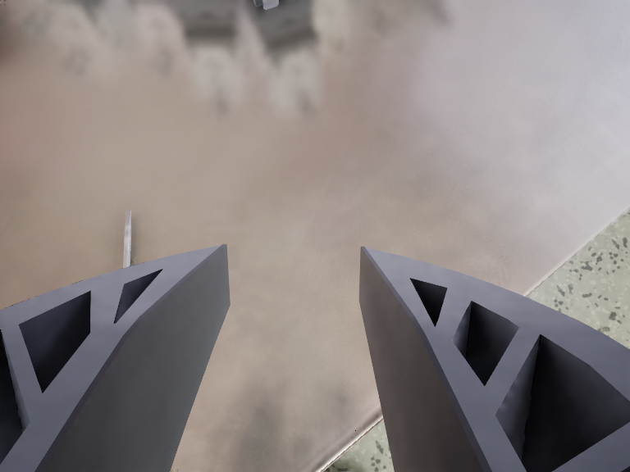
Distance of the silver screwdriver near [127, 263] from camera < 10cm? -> no
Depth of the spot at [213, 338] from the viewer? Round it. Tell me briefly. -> Depth: 10cm.
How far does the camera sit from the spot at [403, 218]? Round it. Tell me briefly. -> The spot at [403, 218] sits about 22cm away.
